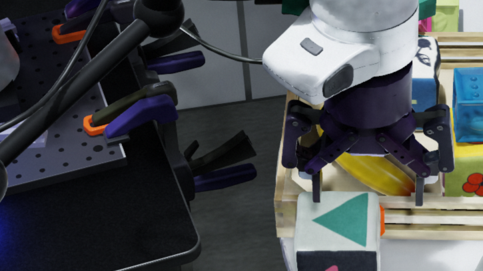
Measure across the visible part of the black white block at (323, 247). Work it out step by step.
Actual size ≈ 8.1 cm
Edge pixels: (293, 247), (379, 247)
Size in the image = 379 − 293 = 86 px
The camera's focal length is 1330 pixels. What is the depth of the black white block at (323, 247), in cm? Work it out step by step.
Depth = focal length × actual size ÷ size in the image = 1330 × 8.1 ÷ 86 = 125.3 cm
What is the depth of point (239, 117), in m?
2.65
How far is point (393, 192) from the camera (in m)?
1.37
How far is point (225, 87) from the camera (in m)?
2.65
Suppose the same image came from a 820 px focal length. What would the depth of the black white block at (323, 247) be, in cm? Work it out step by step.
Depth = focal length × actual size ÷ size in the image = 820 × 8.1 ÷ 86 = 77.2 cm
